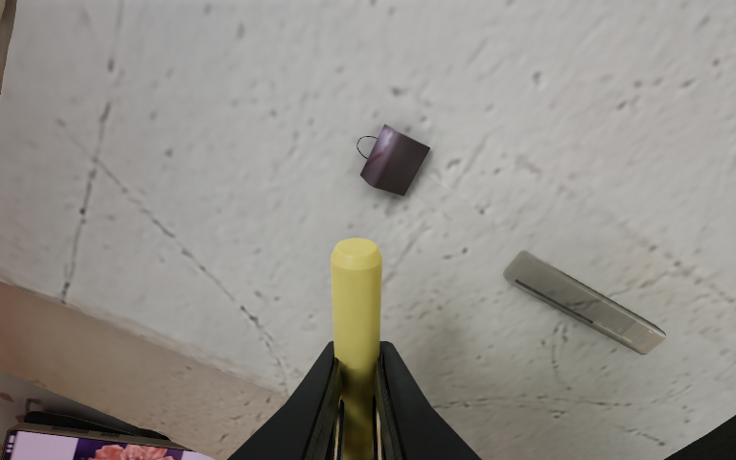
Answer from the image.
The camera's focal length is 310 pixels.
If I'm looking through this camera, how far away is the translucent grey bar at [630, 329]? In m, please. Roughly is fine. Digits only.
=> 0.13
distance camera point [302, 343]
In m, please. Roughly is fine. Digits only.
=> 0.14
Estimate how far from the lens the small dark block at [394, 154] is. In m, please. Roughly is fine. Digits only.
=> 0.10
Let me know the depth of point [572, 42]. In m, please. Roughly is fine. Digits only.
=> 0.10
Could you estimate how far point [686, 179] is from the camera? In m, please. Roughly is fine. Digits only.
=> 0.11
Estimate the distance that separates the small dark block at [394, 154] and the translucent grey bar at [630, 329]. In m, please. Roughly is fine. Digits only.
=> 0.12
